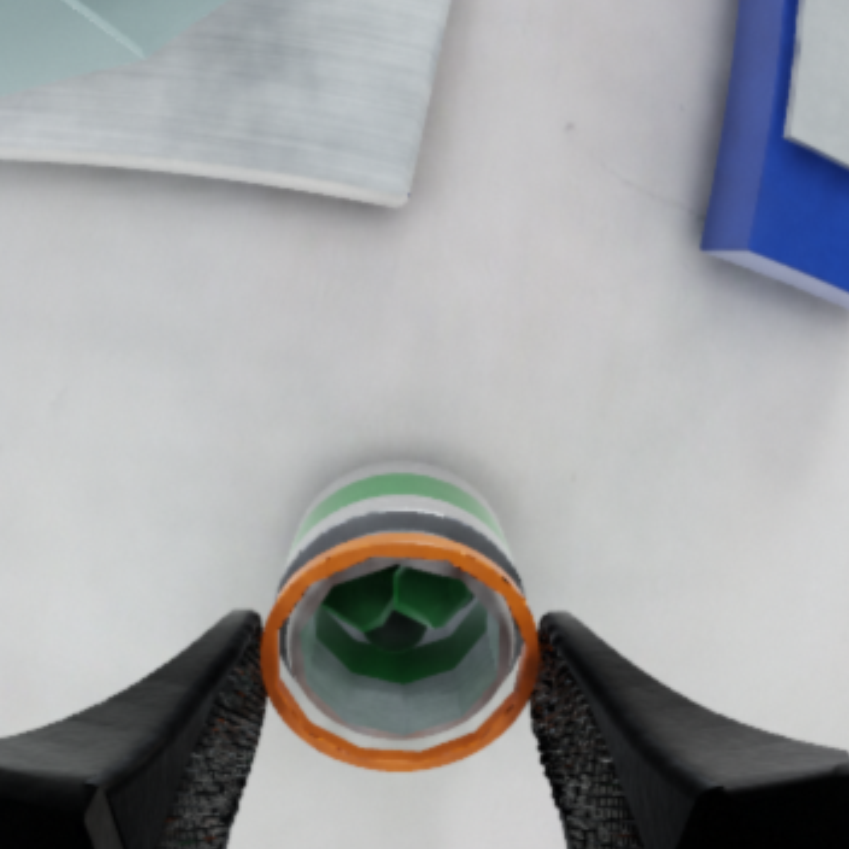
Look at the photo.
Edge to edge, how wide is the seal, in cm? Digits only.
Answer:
5.1
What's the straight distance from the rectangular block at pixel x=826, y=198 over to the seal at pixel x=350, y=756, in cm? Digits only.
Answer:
15.2
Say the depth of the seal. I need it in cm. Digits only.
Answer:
12.7
